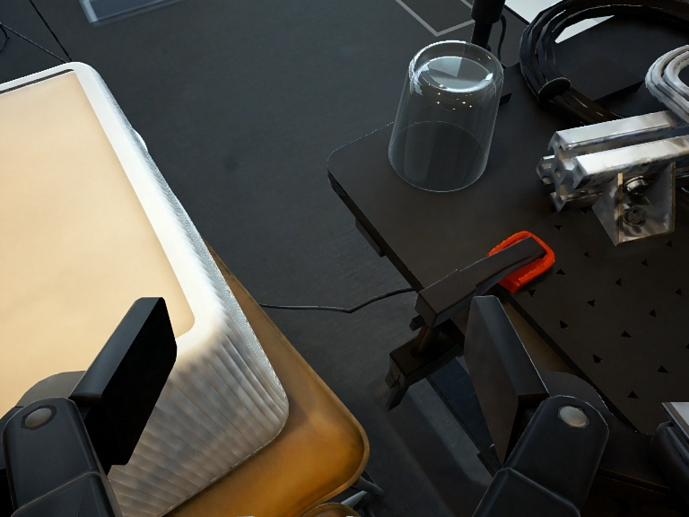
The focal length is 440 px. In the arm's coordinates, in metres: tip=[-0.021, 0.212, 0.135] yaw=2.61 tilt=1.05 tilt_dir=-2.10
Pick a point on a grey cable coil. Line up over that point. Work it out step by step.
Grey cable coil: at (661, 87)
Spot straight below the gripper: (338, 426)
Offset right in the picture ~ 0.223 m
Offset up in the picture ~ 0.194 m
Picture right, in the arm's axes = (cos(yaw), sin(yaw)) = (cos(2.61), sin(2.61)) = (-0.862, 0.507)
Picture up, in the arm's axes = (-sin(yaw), cos(yaw)) = (-0.507, -0.862)
Move = offset right * picture right + offset up * picture up = 0.223 * (-0.862, 0.507) + 0.194 * (-0.507, -0.862) = (-0.291, -0.054) m
New position = tip + move = (-0.021, 0.212) + (-0.291, -0.054) = (-0.312, 0.158) m
Length of the move = sqrt((-0.291)**2 + (-0.054)**2) = 0.296 m
Lined up to begin with (within 0.02 m)? 0.296 >= 0.02, so no
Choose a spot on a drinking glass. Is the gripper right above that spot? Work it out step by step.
Drinking glass: at (452, 112)
Spot straight below the gripper: (338, 426)
Offset right in the picture ~ 0.073 m
Offset up in the picture ~ 0.158 m
Picture right, in the arm's axes = (cos(yaw), sin(yaw)) = (cos(2.61), sin(2.61)) = (-0.862, 0.507)
Picture up, in the arm's axes = (-sin(yaw), cos(yaw)) = (-0.507, -0.862)
Move = offset right * picture right + offset up * picture up = 0.073 * (-0.862, 0.507) + 0.158 * (-0.507, -0.862) = (-0.143, -0.099) m
New position = tip + move = (-0.021, 0.212) + (-0.143, -0.099) = (-0.164, 0.113) m
Length of the move = sqrt((-0.143)**2 + (-0.099)**2) = 0.174 m
Lined up (within 0.02 m)? 0.174 >= 0.02, so no
